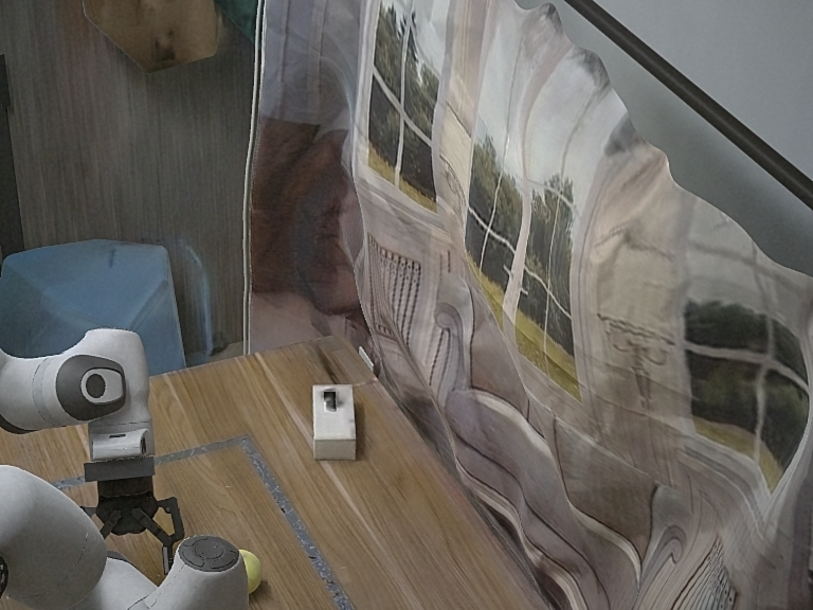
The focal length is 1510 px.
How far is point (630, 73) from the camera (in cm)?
310.0
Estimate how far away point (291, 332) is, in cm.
288.5
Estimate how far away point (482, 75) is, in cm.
202.0
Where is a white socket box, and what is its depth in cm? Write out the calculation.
Pixel: (340, 414)
Endpoints: (313, 423), (354, 422)
Apparent span = √((354 - 313)² + (423 - 422)²) = 41 px
Physical span ≈ 6.6 cm
Depth = focal length · physical span / apparent span = 1510 · 6.6 / 41 = 243.1 cm
